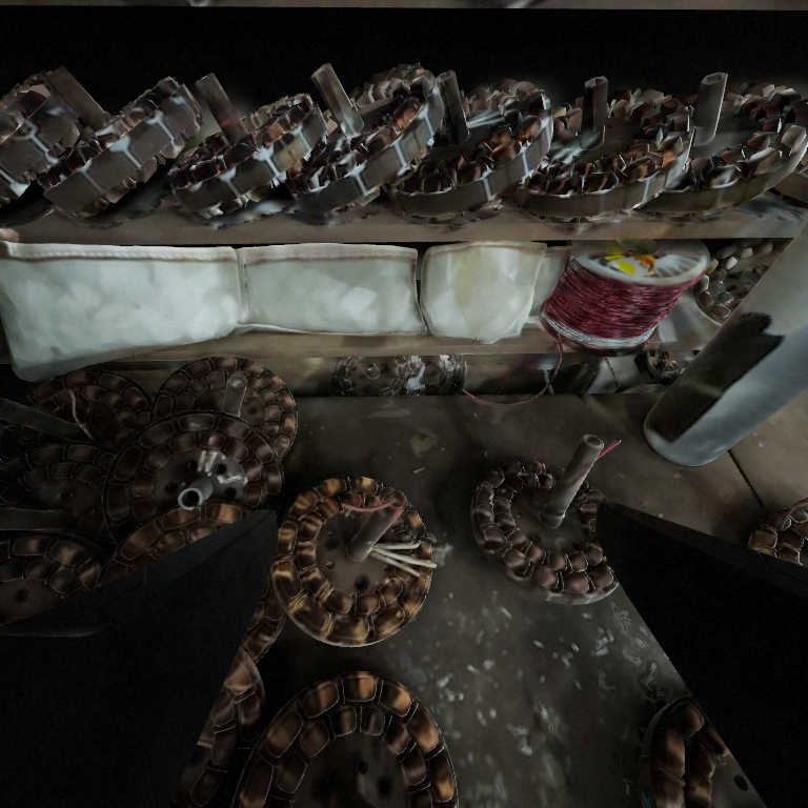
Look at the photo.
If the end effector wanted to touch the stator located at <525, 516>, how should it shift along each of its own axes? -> right: 10.2 centimetres / down: 11.9 centimetres / forward: 21.9 centimetres
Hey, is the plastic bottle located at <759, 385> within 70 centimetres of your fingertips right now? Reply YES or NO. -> YES
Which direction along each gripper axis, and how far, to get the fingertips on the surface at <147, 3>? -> left: 14.5 centimetres / up: 21.9 centimetres / forward: 15.4 centimetres
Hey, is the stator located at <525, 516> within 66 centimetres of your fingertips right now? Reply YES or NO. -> YES
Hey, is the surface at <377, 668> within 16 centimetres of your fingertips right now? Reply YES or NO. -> NO
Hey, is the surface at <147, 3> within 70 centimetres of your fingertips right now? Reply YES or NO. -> YES
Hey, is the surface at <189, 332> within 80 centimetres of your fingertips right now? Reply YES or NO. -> YES
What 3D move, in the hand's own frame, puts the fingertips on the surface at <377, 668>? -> left: 2.9 centimetres / down: 22.3 centimetres / forward: 16.3 centimetres
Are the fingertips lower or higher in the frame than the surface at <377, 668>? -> higher
